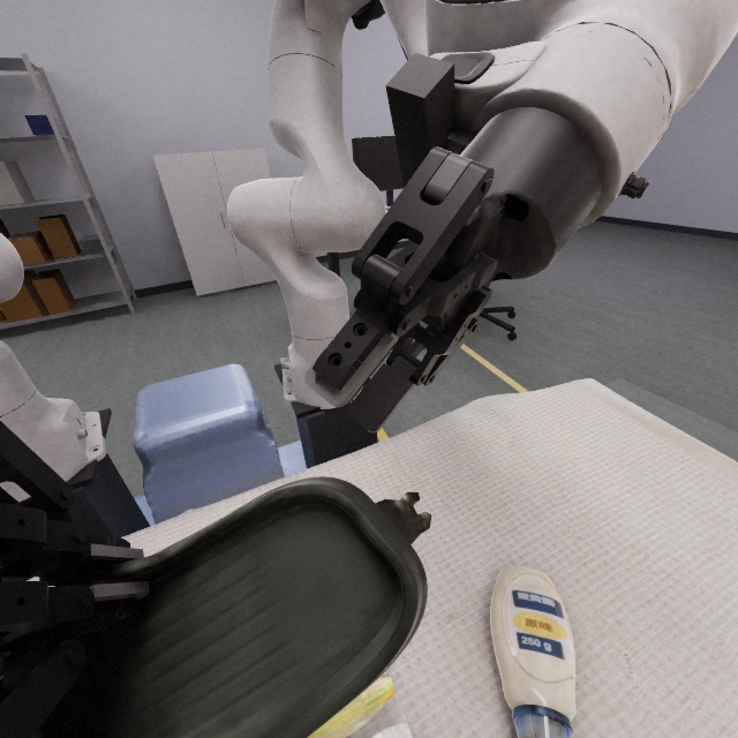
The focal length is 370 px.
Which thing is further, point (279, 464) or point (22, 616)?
point (279, 464)

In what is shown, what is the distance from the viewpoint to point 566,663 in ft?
1.02

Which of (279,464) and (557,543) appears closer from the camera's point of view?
(557,543)

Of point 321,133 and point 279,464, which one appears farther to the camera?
point 279,464

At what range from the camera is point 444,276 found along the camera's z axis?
0.549ft

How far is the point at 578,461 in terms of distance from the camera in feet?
1.81

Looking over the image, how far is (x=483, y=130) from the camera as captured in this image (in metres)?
0.19

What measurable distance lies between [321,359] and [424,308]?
50 mm

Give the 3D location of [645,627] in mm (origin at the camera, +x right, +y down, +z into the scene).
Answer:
(276, 259, 365)

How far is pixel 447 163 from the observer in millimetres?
135

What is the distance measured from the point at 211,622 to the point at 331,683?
0.206 ft

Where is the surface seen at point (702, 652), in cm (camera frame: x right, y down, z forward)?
(31.6, 26.8, 34.5)

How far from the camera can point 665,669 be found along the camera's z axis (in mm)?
336

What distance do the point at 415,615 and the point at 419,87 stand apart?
24.3cm

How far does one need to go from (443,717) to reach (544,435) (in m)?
0.41

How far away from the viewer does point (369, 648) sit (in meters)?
0.15

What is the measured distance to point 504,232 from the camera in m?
0.18
